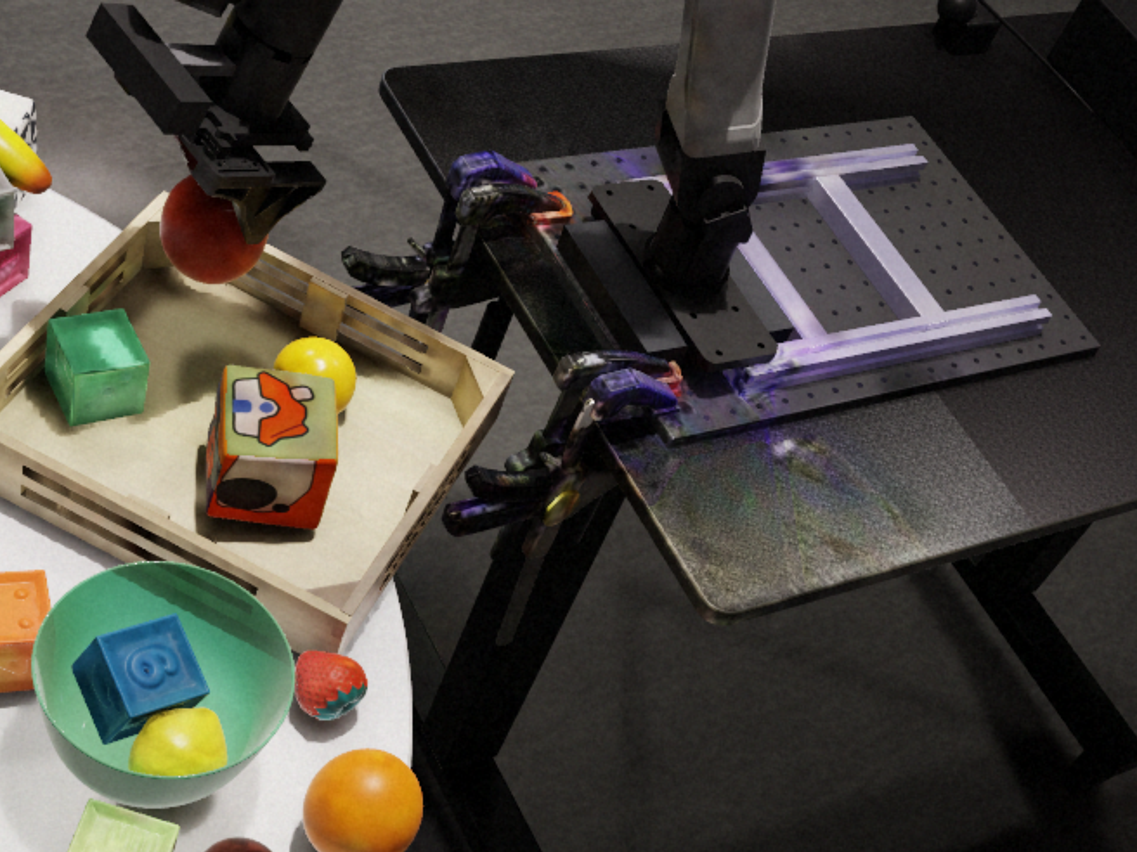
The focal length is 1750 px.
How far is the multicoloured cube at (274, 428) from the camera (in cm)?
120.1
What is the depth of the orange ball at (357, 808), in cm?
104.4
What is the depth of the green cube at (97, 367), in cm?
120.4
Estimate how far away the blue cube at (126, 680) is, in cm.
109.4
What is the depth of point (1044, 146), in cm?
171.5
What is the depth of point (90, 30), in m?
1.071
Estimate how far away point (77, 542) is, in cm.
116.6
